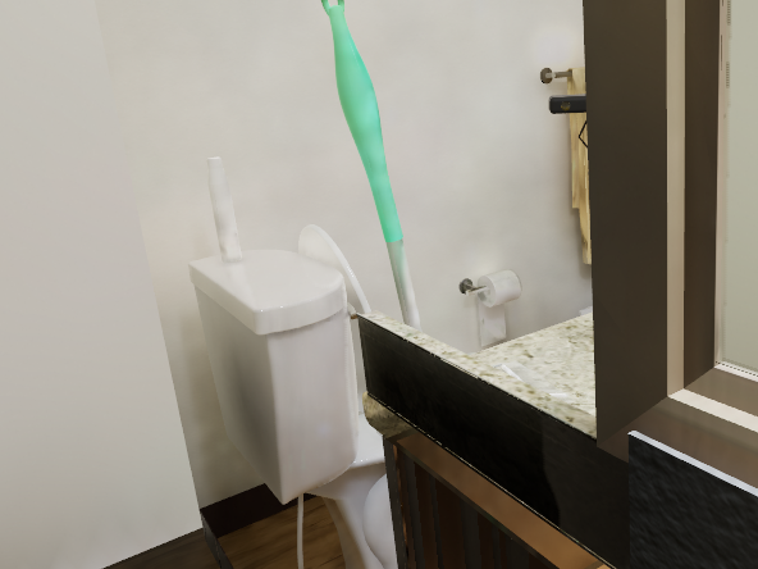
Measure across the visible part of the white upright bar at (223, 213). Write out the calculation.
Actual size: about 21.1 cm
Endpoints: (213, 157), (232, 262)
Size in pixels = sqrt((232 - 213)^2 + (262 - 157)^2) = 107 px
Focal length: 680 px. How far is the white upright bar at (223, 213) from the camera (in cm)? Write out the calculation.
Distance from the camera = focal length * actual size / size in pixels = 680 * 21.1 / 107 = 134.1 cm
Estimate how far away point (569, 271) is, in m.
2.369
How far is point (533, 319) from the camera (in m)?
2.313
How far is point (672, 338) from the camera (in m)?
0.328
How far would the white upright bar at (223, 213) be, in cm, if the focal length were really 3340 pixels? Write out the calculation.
Distance from the camera = focal length * actual size / size in pixels = 3340 * 21.1 / 107 = 658.6 cm
